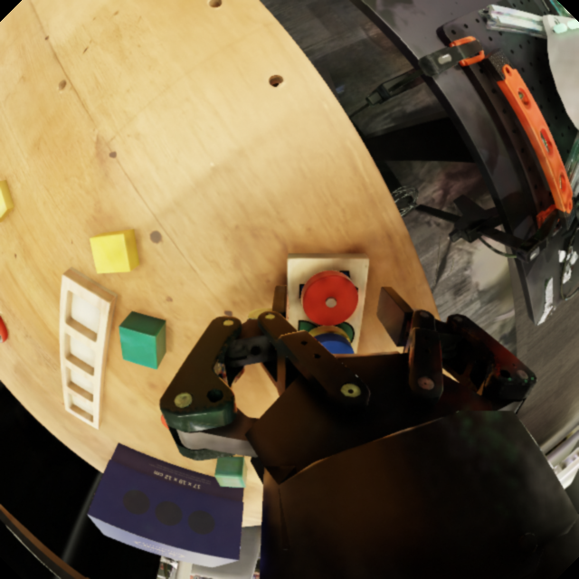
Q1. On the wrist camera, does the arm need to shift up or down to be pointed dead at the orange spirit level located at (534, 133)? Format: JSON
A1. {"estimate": "up"}

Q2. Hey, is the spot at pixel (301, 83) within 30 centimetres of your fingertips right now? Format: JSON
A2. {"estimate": true}

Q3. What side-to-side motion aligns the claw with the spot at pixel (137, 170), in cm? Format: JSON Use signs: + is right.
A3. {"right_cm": -13.0}

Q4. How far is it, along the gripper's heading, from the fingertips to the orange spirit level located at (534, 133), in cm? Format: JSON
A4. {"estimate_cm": 5.7}

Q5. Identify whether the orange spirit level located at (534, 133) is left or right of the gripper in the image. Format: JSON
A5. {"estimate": "right"}

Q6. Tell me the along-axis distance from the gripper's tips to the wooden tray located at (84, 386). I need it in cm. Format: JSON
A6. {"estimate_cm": 1.7}

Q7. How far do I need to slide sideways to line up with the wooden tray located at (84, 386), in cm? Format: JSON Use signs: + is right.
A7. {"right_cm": -25.9}

